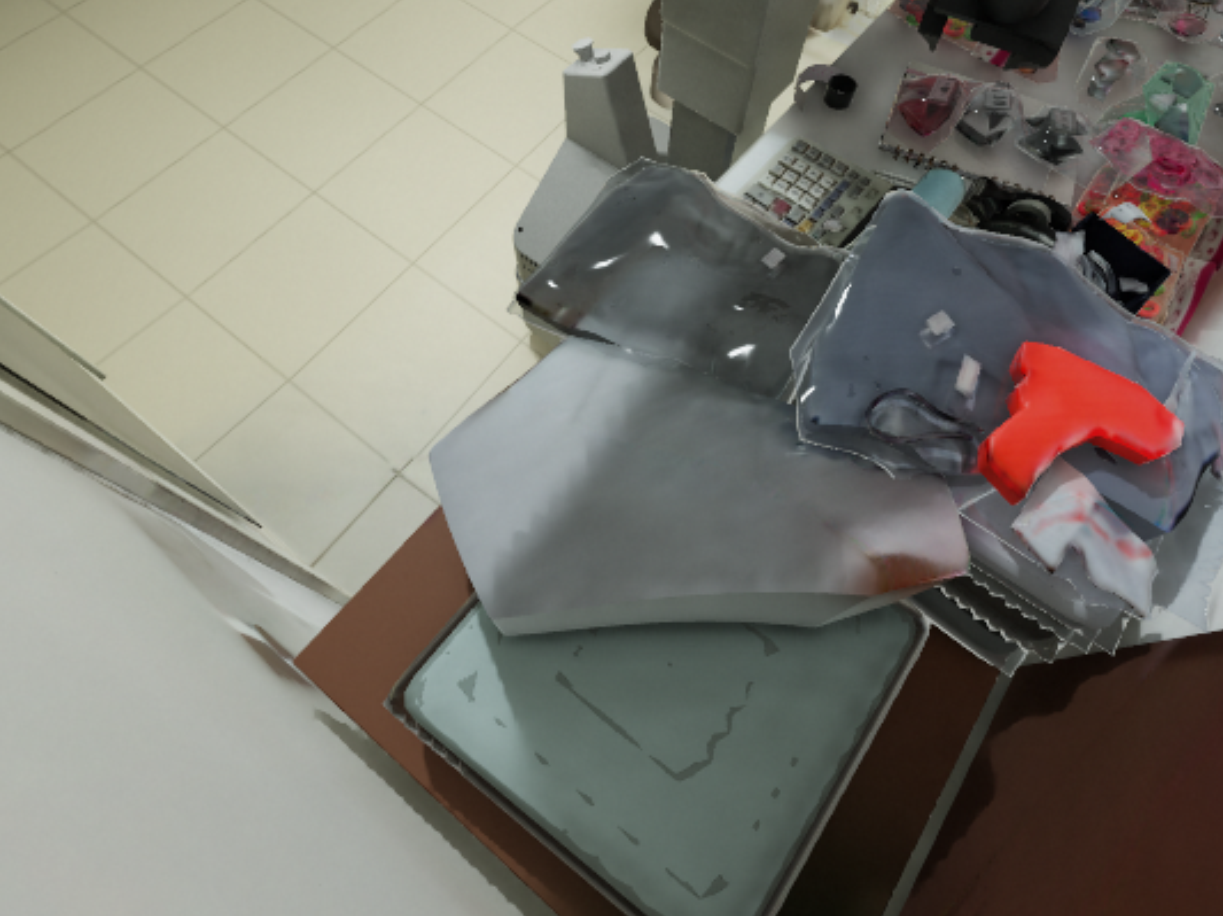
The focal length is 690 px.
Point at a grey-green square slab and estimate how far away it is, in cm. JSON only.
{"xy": [636, 758], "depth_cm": 42.9}
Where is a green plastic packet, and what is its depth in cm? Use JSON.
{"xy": [1173, 113], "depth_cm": 74.5}
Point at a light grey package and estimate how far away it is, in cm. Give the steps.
Position in the image: (668, 494)
Edges: (436, 489), (940, 474)
Apparent size = √((940 − 436)² + (489 − 474)²) = 504 px
Real size ≈ 32.5 cm
Depth = focal length × real size / apparent size = 690 × 32.5 / 504 = 44.5 cm
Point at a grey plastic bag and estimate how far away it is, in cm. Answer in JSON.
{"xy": [643, 237], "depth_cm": 55.8}
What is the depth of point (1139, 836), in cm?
31.5
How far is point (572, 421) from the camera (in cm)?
48.2
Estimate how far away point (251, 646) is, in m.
0.55
